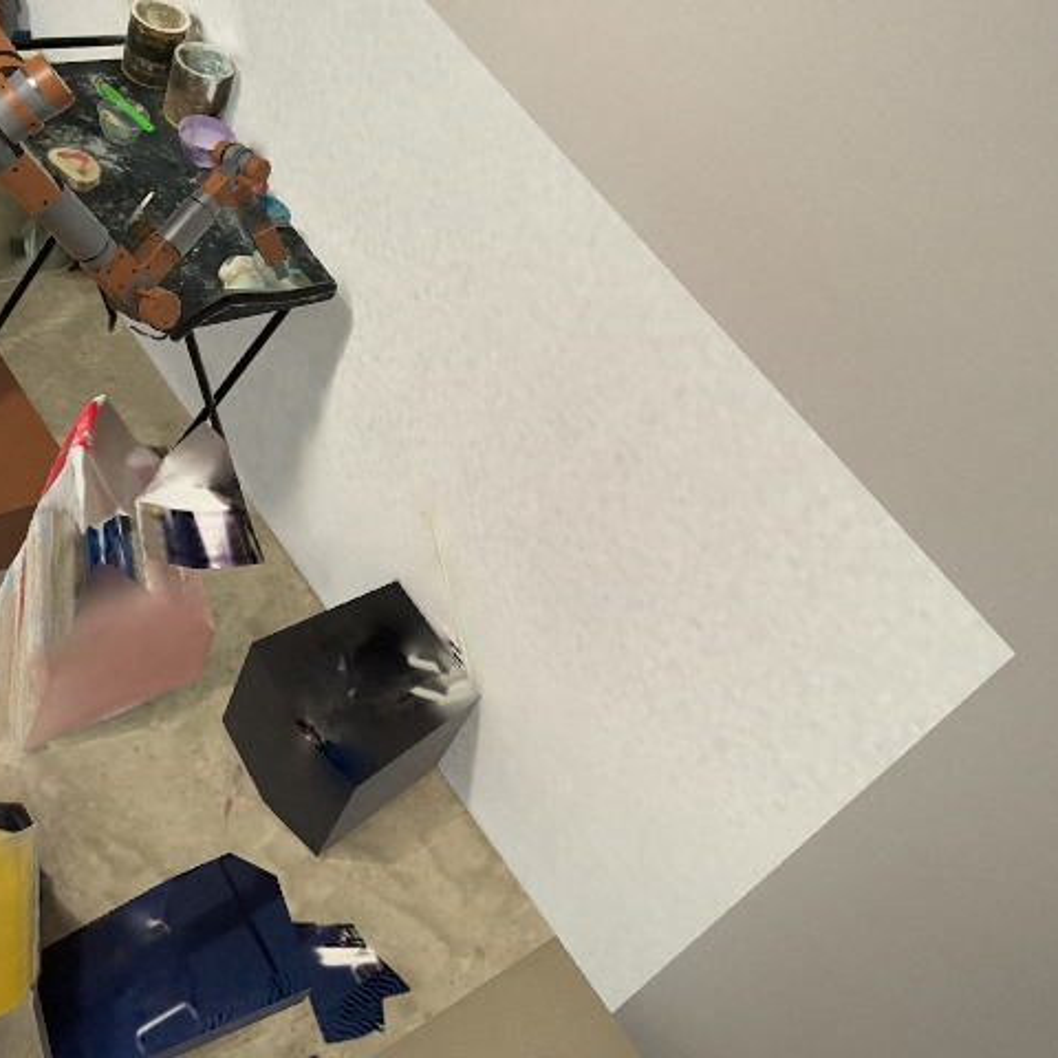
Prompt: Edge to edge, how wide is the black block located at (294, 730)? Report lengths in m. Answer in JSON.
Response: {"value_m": 0.49}

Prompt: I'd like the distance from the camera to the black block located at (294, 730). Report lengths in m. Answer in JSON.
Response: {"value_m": 2.61}

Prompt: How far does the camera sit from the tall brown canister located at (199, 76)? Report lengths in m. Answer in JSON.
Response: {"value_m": 2.69}

